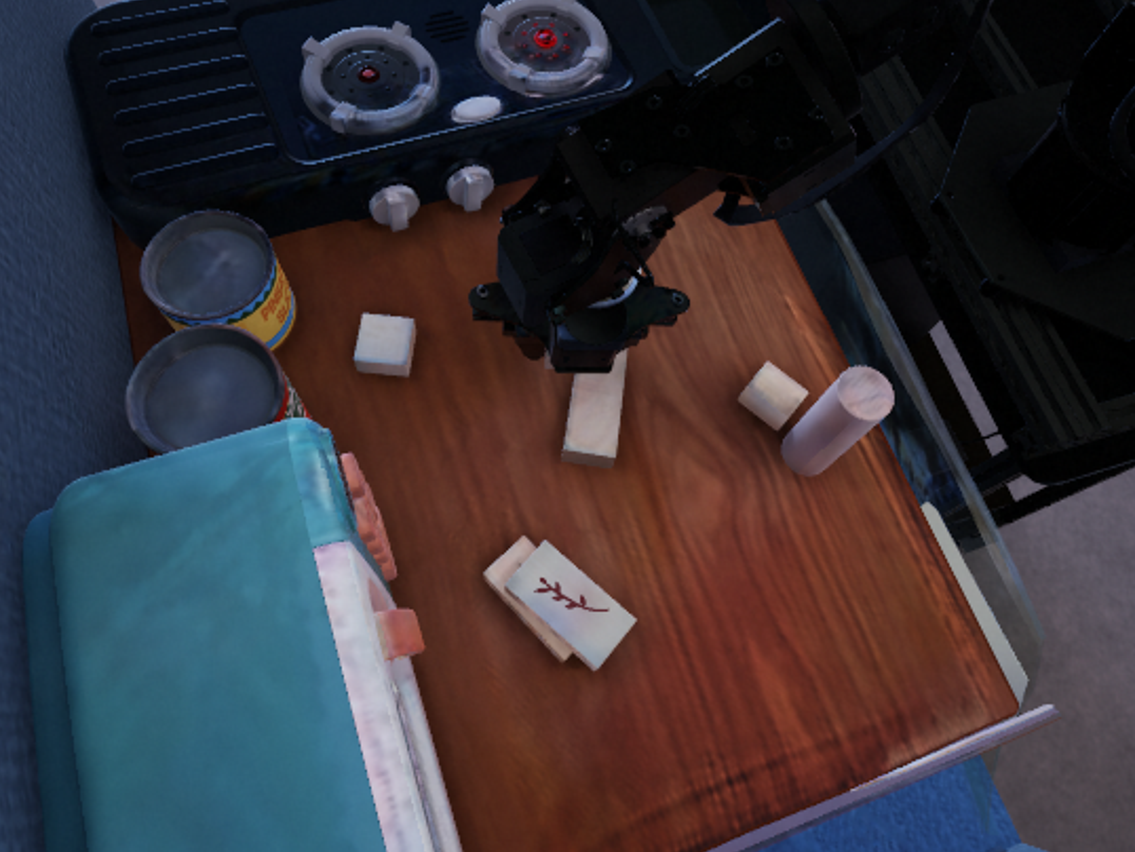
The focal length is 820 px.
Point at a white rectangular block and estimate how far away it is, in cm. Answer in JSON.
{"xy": [541, 589], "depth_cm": 40.7}
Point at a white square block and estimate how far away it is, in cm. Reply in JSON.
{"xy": [385, 351], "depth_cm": 46.4}
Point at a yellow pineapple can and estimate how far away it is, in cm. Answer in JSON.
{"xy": [193, 279], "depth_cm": 43.2}
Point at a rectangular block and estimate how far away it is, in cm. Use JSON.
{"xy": [505, 566], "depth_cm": 42.4}
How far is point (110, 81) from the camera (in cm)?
48.3
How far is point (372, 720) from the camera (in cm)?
26.2
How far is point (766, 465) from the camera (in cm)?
48.1
